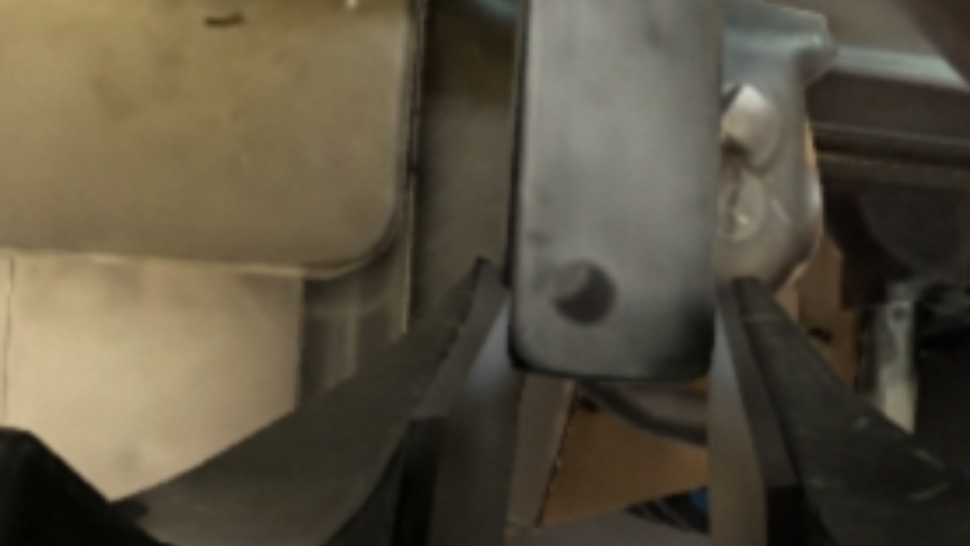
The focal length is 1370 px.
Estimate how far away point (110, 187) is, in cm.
19.1
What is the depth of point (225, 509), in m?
0.077
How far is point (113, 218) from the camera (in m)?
0.191
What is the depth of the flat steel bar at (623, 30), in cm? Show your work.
Physical span ≈ 2.2 cm
Edge pixels: (518, 24), (724, 36)
Span in pixels = √((724 - 518)² + (36 - 24)²) = 206 px
Depth = focal length × physical span / span in pixels = 1370 × 2.2 / 206 = 14.6 cm
